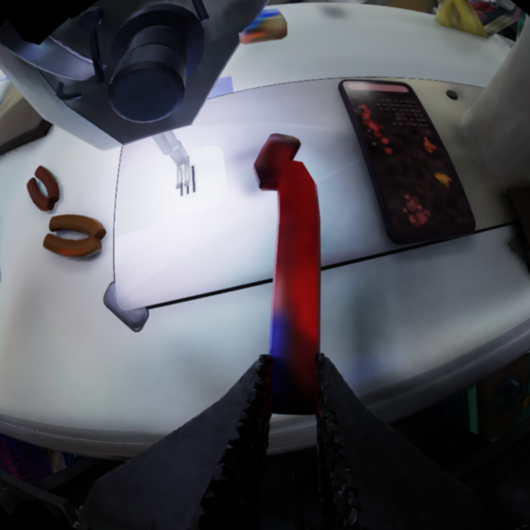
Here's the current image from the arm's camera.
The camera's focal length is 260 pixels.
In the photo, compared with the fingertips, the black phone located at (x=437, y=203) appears higher.
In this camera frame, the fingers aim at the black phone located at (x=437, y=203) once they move up.
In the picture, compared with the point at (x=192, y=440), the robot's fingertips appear higher.
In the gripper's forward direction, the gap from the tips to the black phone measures 0.10 meters.
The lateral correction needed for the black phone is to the right.
